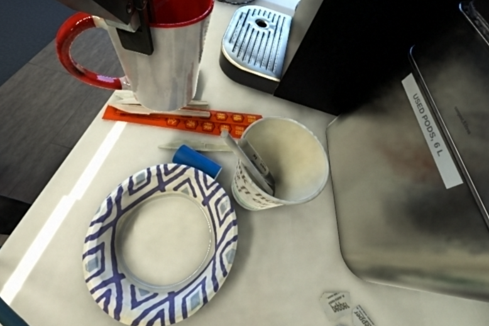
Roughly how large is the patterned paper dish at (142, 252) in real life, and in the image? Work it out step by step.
True size ≈ 14.7 cm
Edges: (108, 194), (211, 297)
Size in pixels = √((211 − 108)² + (297 − 194)²) = 146 px
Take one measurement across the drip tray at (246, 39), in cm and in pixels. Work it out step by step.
True size ≈ 11.9 cm
Edges: (223, 36), (284, 56)
Size in pixels = √((284 − 223)² + (56 − 36)²) = 64 px
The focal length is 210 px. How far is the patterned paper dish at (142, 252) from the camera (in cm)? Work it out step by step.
Depth = focal length × true size ÷ size in pixels = 210 × 14.7 ÷ 146 = 21.1 cm
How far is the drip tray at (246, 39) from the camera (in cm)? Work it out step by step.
Depth = focal length × true size ÷ size in pixels = 210 × 11.9 ÷ 64 = 39.0 cm
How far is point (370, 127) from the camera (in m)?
0.260
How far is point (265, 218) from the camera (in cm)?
27.5
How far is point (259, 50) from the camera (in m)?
0.379
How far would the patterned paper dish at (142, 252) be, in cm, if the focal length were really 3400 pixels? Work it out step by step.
Depth = focal length × true size ÷ size in pixels = 3400 × 14.7 ÷ 146 = 342.3 cm
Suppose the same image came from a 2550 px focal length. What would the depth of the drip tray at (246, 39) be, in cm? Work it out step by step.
Depth = focal length × true size ÷ size in pixels = 2550 × 11.9 ÷ 64 = 474.1 cm
